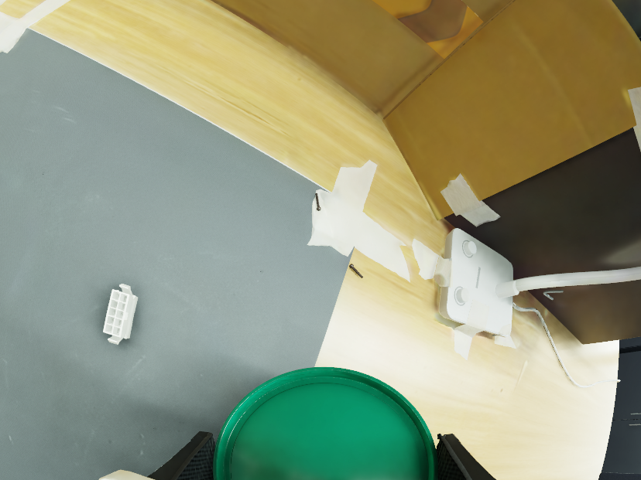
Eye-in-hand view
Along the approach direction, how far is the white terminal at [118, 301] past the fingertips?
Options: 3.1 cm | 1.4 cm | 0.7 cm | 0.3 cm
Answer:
3.1 cm
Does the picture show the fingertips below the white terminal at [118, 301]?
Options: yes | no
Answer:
yes
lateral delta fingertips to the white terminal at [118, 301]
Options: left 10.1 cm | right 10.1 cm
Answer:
left 10.1 cm
